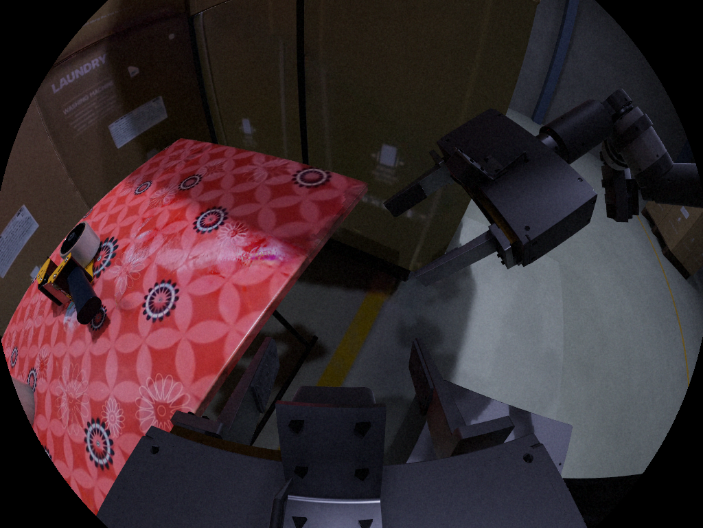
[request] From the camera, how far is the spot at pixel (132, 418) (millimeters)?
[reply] The spot at pixel (132, 418) has a depth from the camera of 160mm.
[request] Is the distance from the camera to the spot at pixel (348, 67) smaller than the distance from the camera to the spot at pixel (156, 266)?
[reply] No
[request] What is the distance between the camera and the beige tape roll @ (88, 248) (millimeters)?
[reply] The beige tape roll @ (88, 248) is at a depth of 257mm.
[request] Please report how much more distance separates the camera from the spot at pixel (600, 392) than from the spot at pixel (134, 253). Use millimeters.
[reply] The camera's distance to the spot at pixel (600, 392) is greater than its distance to the spot at pixel (134, 253) by 469mm.
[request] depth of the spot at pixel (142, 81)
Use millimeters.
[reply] The distance from the camera to the spot at pixel (142, 81) is 478mm.
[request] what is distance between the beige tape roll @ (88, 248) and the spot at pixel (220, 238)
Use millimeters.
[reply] The straight-line distance between the beige tape roll @ (88, 248) and the spot at pixel (220, 238) is 284mm.
